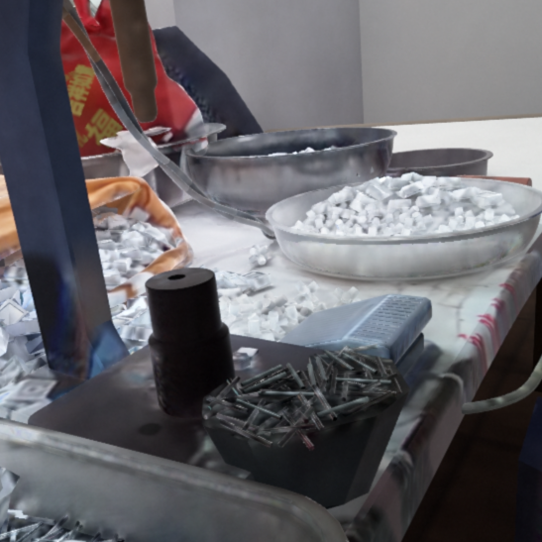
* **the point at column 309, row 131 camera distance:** 948 mm.
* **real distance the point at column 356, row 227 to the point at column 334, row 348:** 308 mm.
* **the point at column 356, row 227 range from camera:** 635 mm.
